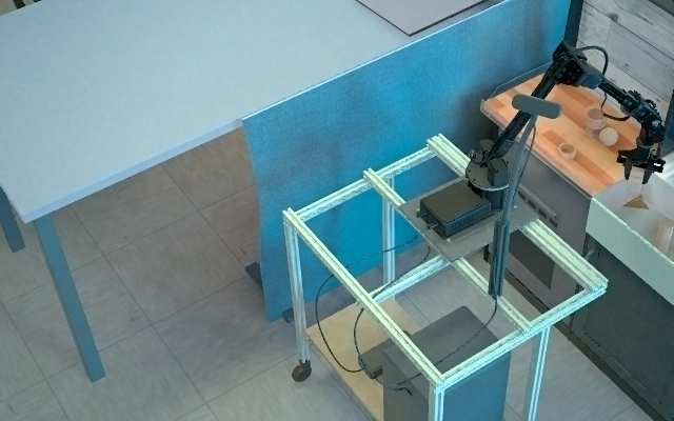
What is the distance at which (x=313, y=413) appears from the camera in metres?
2.57

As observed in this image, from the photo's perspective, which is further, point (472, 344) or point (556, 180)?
point (556, 180)

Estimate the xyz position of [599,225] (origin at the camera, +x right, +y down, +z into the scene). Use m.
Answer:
(0.584, 0.034, 2.315)

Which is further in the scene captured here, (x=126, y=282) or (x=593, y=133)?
(x=126, y=282)

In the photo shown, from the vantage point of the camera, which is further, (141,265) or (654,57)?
(141,265)

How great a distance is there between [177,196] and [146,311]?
1.447ft

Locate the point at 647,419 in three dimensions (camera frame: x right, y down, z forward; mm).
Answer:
(751, 506, 2519)

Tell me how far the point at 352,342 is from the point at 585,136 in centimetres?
73.7

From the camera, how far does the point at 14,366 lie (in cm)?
271.0

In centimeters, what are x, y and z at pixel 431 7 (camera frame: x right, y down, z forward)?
(22.8, -49.1, 252.1)

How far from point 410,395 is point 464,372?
0.21m

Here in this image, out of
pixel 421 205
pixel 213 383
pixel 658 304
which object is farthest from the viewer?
pixel 213 383

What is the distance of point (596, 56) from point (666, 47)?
0.765ft

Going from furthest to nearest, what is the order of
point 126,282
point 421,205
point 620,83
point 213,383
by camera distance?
point 126,282, point 213,383, point 620,83, point 421,205

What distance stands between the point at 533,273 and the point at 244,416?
0.82m

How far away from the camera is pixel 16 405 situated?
8.611ft

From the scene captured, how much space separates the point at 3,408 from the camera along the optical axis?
261.9cm

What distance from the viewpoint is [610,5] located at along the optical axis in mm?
2356

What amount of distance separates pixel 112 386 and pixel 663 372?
135.1 centimetres

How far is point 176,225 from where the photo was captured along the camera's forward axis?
304.3 centimetres

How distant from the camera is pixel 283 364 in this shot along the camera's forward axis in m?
2.68

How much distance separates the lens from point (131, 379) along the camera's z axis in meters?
2.67

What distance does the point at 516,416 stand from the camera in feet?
8.34
